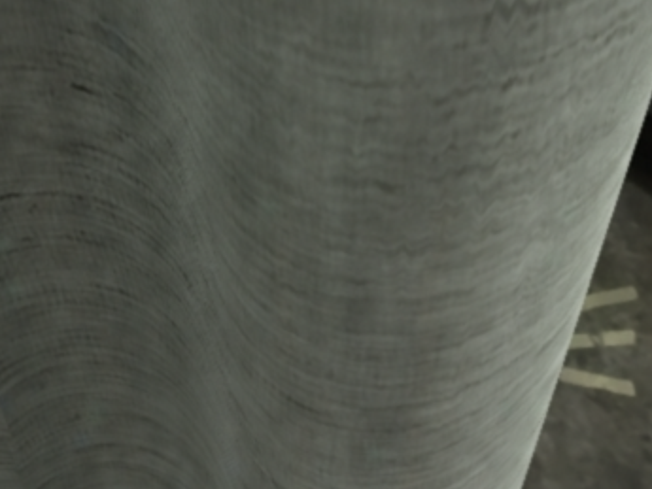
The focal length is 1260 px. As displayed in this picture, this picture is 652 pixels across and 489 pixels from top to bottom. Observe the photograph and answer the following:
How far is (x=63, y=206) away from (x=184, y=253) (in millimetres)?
37

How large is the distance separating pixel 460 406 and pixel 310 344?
3.3cm

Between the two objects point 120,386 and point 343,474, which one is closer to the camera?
point 343,474

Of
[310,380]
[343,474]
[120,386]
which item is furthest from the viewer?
[120,386]

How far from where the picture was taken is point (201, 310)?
9.63 inches

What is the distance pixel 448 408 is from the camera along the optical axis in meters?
0.212

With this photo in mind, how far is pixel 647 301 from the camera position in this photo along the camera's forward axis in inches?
72.28

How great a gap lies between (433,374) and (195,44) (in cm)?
6.8

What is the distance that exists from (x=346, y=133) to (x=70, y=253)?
136 mm

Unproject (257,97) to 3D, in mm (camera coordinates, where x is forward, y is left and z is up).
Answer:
(157, 8, 18)

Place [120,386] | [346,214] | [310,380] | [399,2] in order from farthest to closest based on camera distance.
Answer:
[120,386] → [310,380] → [346,214] → [399,2]

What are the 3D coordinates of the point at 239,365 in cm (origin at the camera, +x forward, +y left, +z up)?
(22.4, 1.5, -2.1)

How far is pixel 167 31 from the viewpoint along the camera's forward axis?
0.609 ft

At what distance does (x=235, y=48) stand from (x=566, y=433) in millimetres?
1613

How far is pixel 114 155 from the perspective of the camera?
0.243m

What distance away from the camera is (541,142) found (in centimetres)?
16.2

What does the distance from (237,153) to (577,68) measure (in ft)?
0.155

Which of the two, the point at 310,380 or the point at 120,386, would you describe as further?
the point at 120,386

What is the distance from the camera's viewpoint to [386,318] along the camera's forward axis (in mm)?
185

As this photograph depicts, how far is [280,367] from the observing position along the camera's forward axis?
20.7cm

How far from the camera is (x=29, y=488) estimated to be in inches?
13.27

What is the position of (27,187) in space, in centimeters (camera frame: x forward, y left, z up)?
(25.9, 6.1, 1.2)
